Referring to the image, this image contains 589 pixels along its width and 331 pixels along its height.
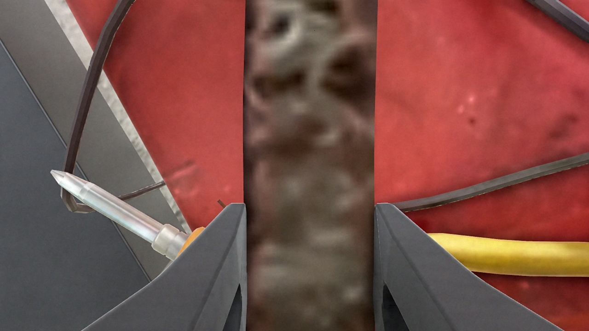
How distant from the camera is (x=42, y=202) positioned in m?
0.57

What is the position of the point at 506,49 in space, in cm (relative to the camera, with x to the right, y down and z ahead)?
(6.7, -3.6, 18.1)

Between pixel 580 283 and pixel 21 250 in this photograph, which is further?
pixel 21 250

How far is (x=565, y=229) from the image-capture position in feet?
0.61

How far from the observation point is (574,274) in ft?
0.59

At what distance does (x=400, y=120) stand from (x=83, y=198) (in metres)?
0.10

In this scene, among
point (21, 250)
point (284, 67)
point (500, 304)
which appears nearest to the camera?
point (500, 304)

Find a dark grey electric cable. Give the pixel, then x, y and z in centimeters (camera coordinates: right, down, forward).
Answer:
(73, 136), at (-7.2, -0.9, 18.7)

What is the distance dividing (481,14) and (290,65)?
0.338 feet

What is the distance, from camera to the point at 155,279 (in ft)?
0.23

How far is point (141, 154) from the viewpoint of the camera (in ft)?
2.69

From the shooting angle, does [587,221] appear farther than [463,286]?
Yes

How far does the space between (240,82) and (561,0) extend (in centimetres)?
10.4

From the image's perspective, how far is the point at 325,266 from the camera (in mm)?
105

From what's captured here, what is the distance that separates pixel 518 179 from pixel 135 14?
131 mm

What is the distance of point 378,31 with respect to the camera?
0.18m

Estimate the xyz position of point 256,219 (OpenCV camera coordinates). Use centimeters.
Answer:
(-0.7, 1.0, 10.4)

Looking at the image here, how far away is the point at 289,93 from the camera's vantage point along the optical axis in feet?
0.33
